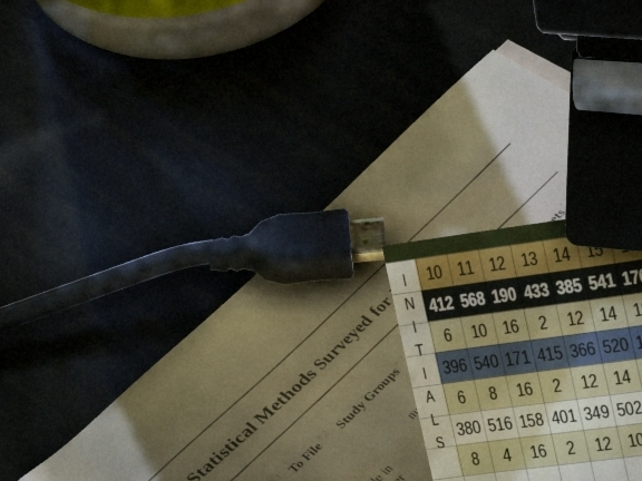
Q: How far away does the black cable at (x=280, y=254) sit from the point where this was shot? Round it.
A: 62 centimetres
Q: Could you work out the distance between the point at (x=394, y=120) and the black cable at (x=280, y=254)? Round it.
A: 7 centimetres
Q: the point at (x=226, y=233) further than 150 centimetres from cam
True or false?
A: false
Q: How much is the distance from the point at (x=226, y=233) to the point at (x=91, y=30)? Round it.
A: 8 centimetres
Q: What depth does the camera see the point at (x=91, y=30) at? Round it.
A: 69 centimetres
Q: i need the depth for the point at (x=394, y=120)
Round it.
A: 67 centimetres
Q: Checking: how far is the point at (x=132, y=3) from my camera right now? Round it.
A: 67 centimetres
